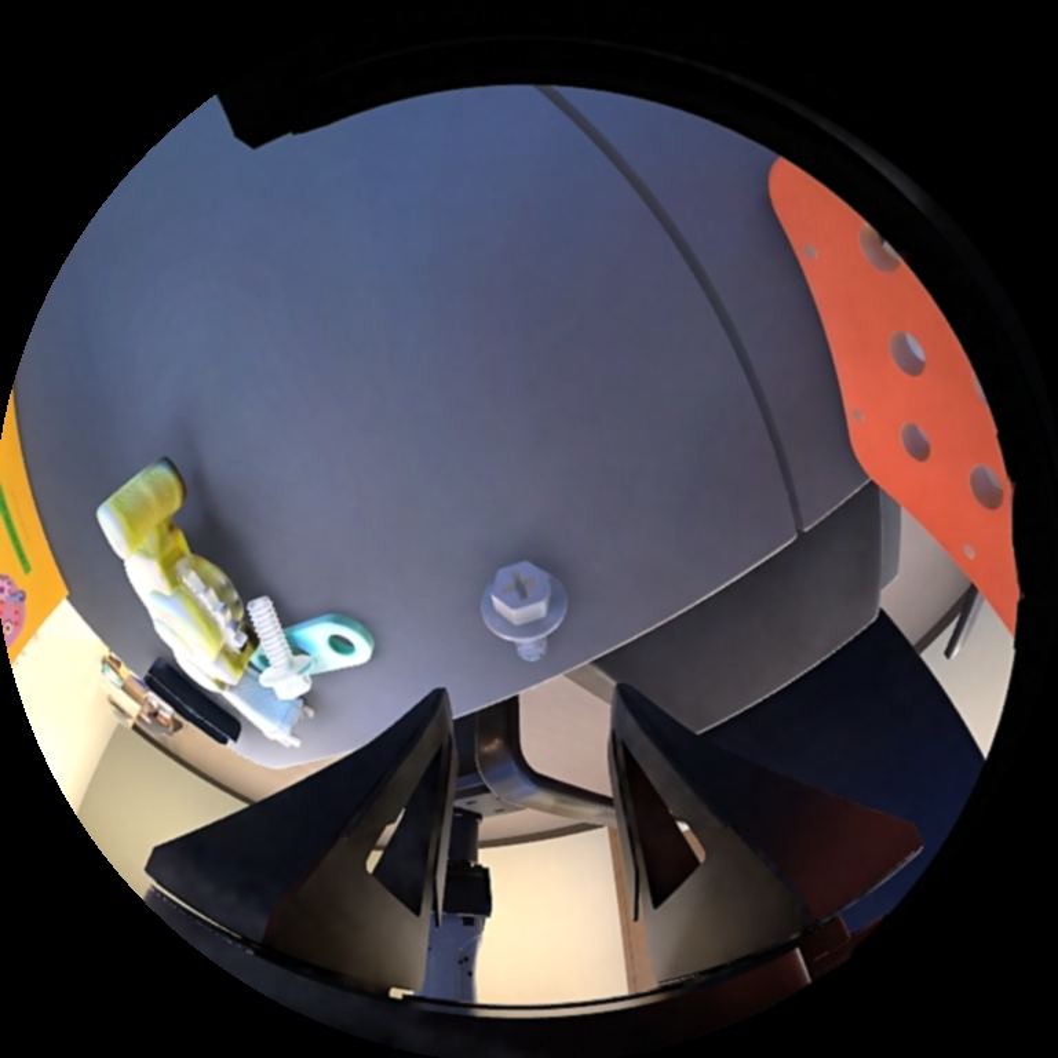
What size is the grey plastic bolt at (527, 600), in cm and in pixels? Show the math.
Physical size ~ 2.8 cm
Endpoints: (505, 639), (544, 571)
Apparent size = sqrt((544 - 505)**2 + (639 - 571)**2) = 78 px
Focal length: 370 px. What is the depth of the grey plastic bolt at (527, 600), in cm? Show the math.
Depth = focal length * physical size / apparent size = 370 * 2.8 / 78 = 13.3 cm
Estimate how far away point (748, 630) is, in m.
0.397
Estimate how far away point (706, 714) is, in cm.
50.7
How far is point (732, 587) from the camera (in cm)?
35.6
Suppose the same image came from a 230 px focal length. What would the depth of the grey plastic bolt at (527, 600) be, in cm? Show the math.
Depth = focal length * physical size / apparent size = 230 * 2.8 / 78 = 8.3 cm
